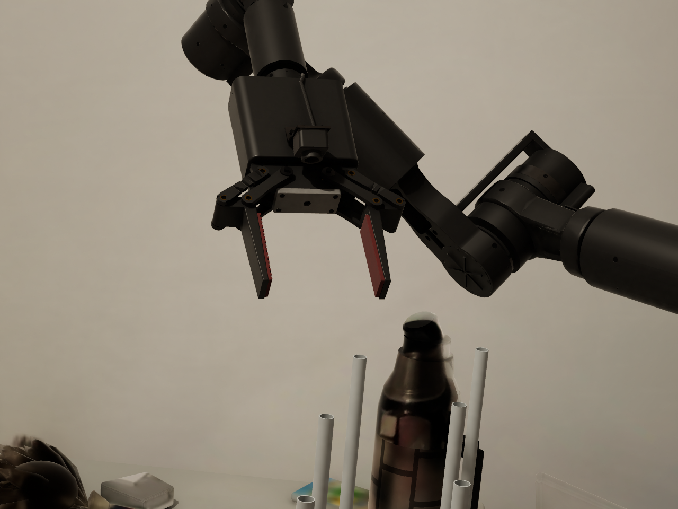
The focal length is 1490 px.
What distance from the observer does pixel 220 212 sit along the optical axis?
117.3 cm

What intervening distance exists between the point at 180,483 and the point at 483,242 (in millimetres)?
912

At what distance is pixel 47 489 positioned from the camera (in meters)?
1.925

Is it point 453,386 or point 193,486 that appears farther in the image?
point 193,486

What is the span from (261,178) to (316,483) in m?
0.260

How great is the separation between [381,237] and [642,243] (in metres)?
0.243

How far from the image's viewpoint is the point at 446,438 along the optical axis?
69.18 inches

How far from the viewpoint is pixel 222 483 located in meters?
2.150

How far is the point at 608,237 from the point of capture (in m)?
1.296

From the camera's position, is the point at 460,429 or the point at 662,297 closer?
the point at 460,429

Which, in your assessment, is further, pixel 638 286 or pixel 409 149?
pixel 409 149

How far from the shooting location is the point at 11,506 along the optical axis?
6.192 feet

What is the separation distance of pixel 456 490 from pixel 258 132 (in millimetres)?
388

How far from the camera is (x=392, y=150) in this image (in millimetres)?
1364

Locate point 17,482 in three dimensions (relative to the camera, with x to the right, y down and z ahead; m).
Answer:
(-0.411, 0.291, 1.909)

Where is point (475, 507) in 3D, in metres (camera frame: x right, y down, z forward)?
(0.161, 0.298, 1.763)

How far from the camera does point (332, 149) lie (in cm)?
122.3
